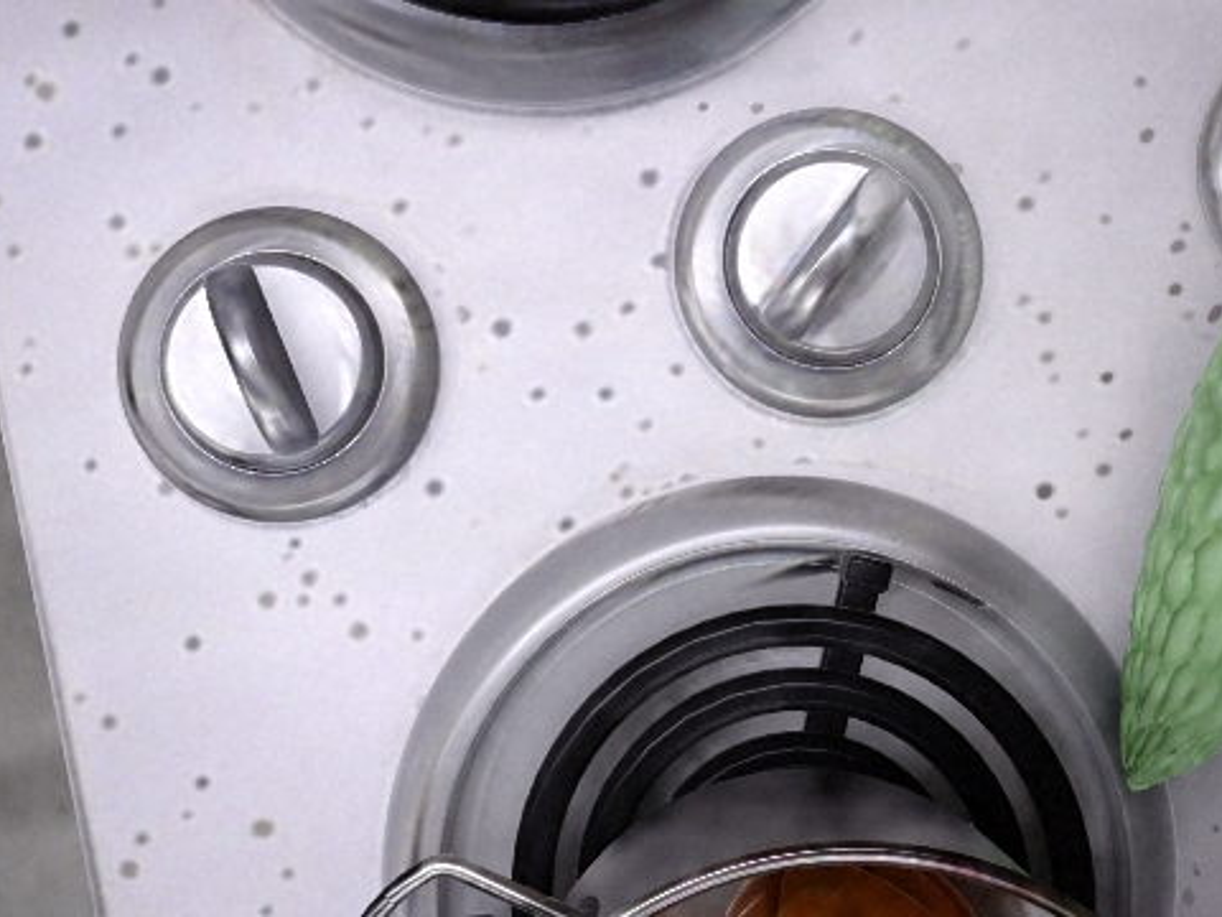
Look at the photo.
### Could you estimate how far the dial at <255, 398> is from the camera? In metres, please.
0.205 metres.

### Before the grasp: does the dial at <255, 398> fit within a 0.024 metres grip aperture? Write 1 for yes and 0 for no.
0

